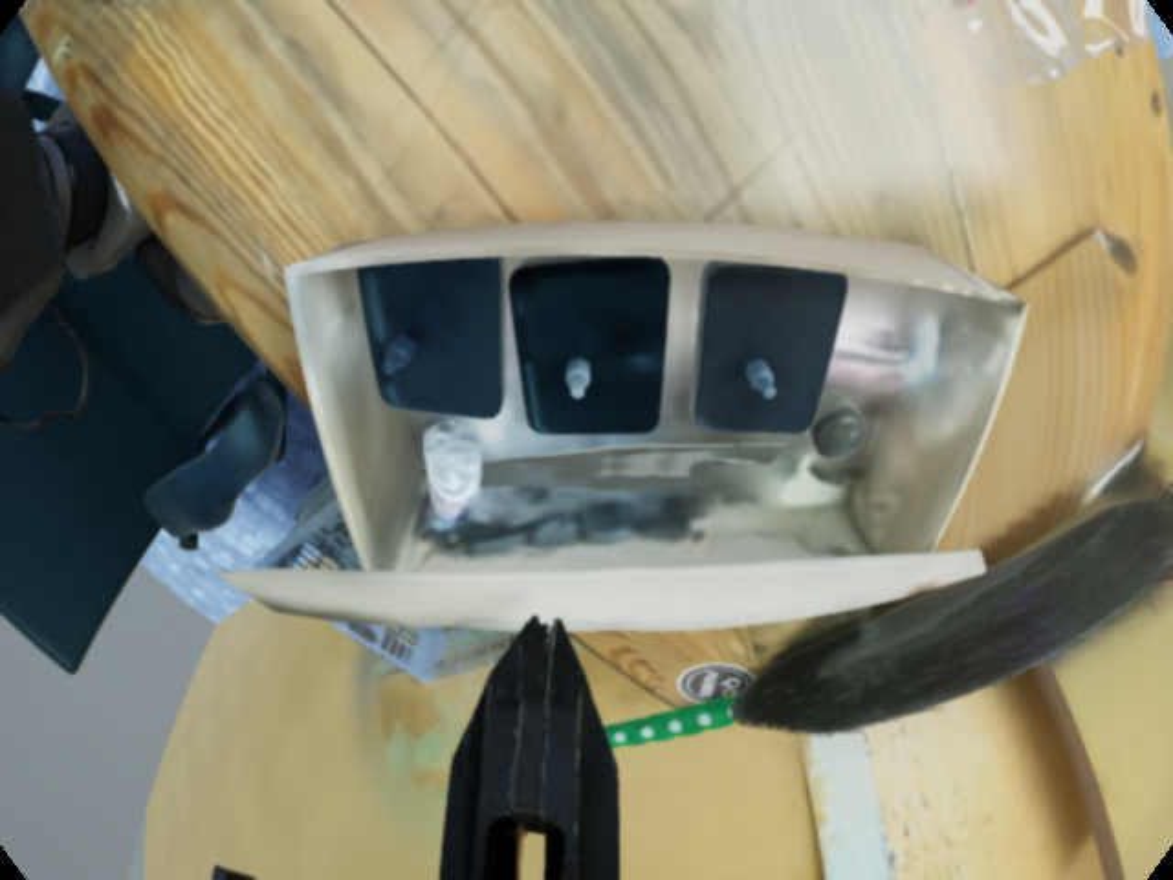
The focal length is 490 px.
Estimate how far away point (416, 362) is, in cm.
15.3
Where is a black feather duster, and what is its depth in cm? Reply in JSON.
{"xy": [1089, 567], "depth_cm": 16.6}
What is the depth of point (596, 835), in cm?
7.1
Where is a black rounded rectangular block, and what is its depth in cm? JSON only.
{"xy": [581, 362], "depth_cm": 14.3}
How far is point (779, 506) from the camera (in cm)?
17.9
